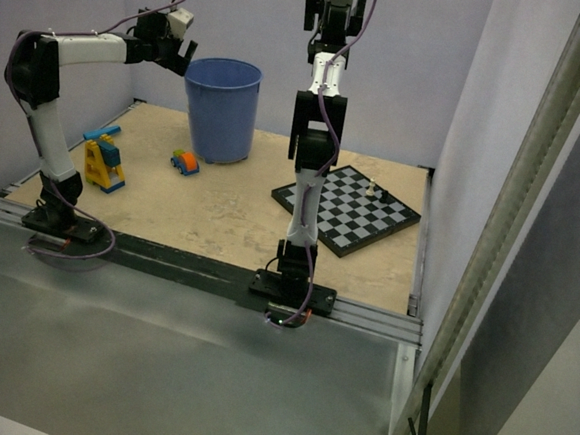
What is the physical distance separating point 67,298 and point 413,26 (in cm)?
121.0

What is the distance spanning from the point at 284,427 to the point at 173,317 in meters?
0.333

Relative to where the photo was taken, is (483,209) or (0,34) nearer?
(483,209)

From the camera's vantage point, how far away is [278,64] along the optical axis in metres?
1.624

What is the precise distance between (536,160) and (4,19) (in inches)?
51.62

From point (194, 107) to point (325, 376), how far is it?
87.4cm

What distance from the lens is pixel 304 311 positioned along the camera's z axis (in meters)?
1.069

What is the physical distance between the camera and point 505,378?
75.5 cm

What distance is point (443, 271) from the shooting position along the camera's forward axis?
1013mm

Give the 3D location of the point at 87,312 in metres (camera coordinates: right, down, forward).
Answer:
(-0.427, 0.201, 0.998)

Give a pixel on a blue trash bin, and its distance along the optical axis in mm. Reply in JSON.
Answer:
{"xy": [235, 94], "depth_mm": 1363}

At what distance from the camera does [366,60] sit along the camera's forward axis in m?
1.529

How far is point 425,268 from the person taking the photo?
128.1 centimetres

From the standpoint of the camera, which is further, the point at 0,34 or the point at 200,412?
the point at 0,34

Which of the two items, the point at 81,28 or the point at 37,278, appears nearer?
the point at 37,278

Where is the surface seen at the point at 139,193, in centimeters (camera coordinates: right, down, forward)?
(-43.3, -6.9, 136.2)

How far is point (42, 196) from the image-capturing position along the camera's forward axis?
45.17 inches

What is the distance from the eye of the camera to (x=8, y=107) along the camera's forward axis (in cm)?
130.3
